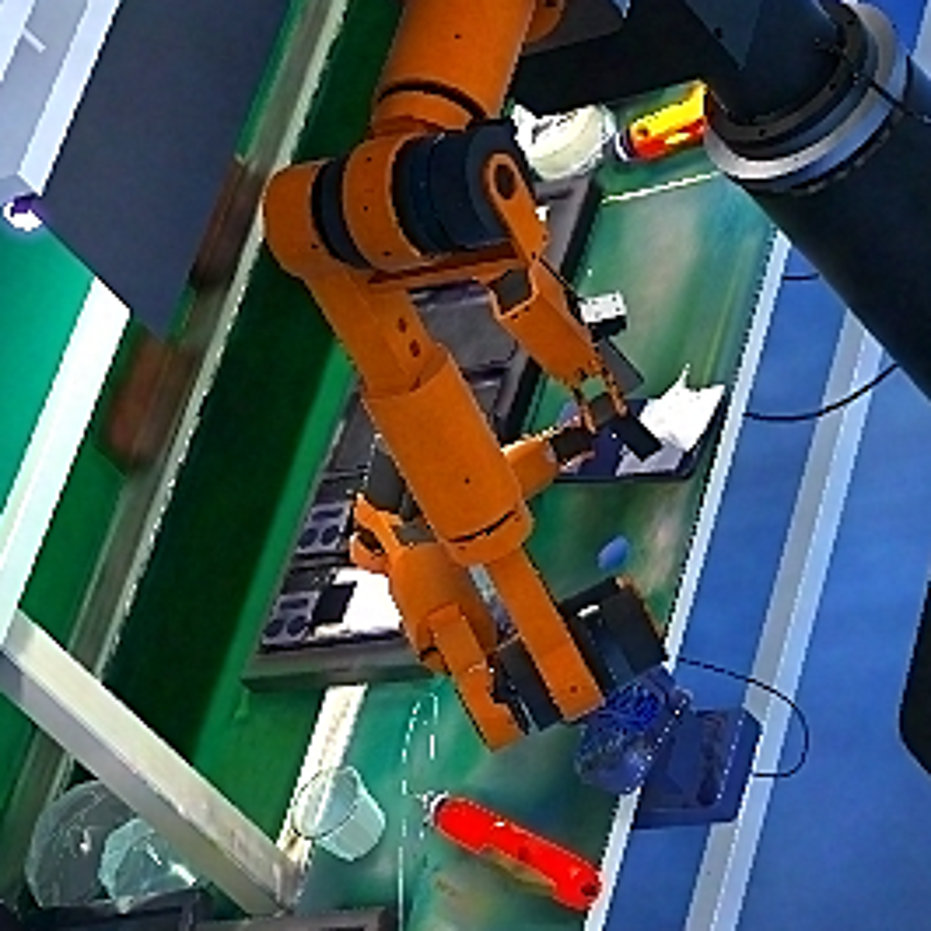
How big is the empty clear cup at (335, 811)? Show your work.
Real size ≈ 7.2 cm
Edge pixels: (308, 784), (370, 846)
Size in pixels = sqrt((370 - 308)^2 + (846 - 784)^2) = 88 px
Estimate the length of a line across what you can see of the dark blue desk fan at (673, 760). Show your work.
Real size ≈ 9.8 cm
Edge pixels: (644, 829), (696, 710)
Size in pixels = sqrt((696 - 644)^2 + (829 - 710)^2) = 130 px
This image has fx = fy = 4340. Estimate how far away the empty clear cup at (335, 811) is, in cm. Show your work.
Distance from the camera = focal length * real size / size in pixels = 4340 * 7.2 / 88 = 355.1 cm
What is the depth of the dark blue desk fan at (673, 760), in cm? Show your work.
Distance from the camera = focal length * real size / size in pixels = 4340 * 9.8 / 130 = 327.2 cm
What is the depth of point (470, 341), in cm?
369.5
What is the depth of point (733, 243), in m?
3.586
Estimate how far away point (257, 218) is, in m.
4.043
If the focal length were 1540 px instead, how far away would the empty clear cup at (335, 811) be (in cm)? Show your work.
Distance from the camera = focal length * real size / size in pixels = 1540 * 7.2 / 88 = 126.0 cm
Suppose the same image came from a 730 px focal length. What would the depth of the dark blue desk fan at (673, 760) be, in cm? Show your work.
Distance from the camera = focal length * real size / size in pixels = 730 * 9.8 / 130 = 55.0 cm
